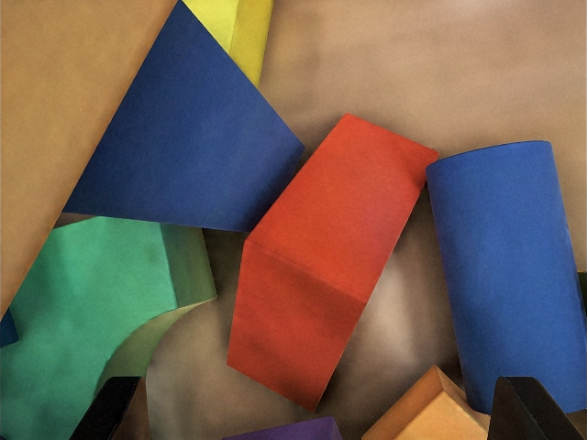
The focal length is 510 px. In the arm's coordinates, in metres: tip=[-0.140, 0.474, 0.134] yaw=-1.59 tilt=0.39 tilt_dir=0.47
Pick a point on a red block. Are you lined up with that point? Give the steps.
Red block: at (293, 268)
Going straight down, the gripper lands at: (340, 351)
Offset right in the image: about -0.010 m
Offset up in the image: about 0.025 m
Image right, in the arm's axes = (cos(yaw), sin(yaw)) = (cos(-1.59), sin(-1.59)) = (-0.019, -1.000)
Image up, in the arm's axes = (-sin(yaw), cos(yaw)) = (1.000, -0.019)
Move = offset right * image right + offset up * image up = -0.010 * (-0.019, -1.000) + 0.025 * (1.000, -0.019) = (0.025, 0.010) m
Goal = tip + move = (-0.140, 0.474) + (0.025, 0.010) = (-0.115, 0.484) m
Length of the move = sqrt(0.025^2 + 0.010^2) = 0.027 m
Lined up (within 0.02 m)? 0.027 >= 0.02, so no
